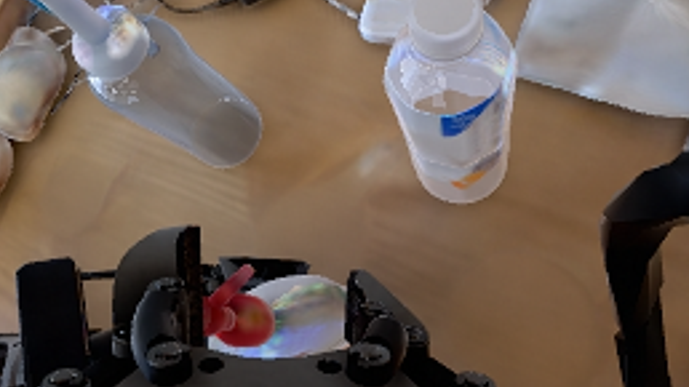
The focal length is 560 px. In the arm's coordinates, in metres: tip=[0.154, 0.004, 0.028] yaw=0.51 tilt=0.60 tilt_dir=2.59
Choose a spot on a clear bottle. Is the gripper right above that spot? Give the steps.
Clear bottle: at (463, 102)
Going straight down, the gripper lands at: (335, 300)
Gap right in the image ≈ 0.072 m
Gap up in the image ≈ 0.080 m
Image right, in the arm's axes = (cos(yaw), sin(yaw)) = (cos(0.51), sin(0.51)) = (0.873, 0.488)
Image up, in the arm's axes = (-sin(yaw), cos(yaw)) = (-0.488, 0.873)
Move = gap right · image right + gap up · image up = 0.072 · (0.873, 0.488) + 0.080 · (-0.488, 0.873) = (0.024, 0.105) m
Target = tip + move = (0.154, 0.004) + (0.024, 0.105) = (0.178, 0.109) m
Distance to move = √(0.024² + 0.105²) = 0.108 m
Lined up (within 0.02 m)? 0.108 ≥ 0.02, so no
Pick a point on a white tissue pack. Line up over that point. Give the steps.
White tissue pack: at (596, 36)
Going straight down, the gripper lands at: (335, 300)
Gap right in the image ≈ 0.155 m
Gap up in the image ≈ 0.163 m
Image right, in the arm's axes = (cos(yaw), sin(yaw)) = (cos(0.51), sin(0.51)) = (0.873, 0.488)
Image up, in the arm's axes = (-sin(yaw), cos(yaw)) = (-0.488, 0.873)
Move = gap right · image right + gap up · image up = 0.155 · (0.873, 0.488) + 0.163 · (-0.488, 0.873) = (0.056, 0.218) m
Target = tip + move = (0.154, 0.004) + (0.056, 0.218) = (0.210, 0.222) m
Distance to move = √(0.056² + 0.218²) = 0.225 m
Lined up already (within 0.02 m)? 0.225 ≥ 0.02, so no
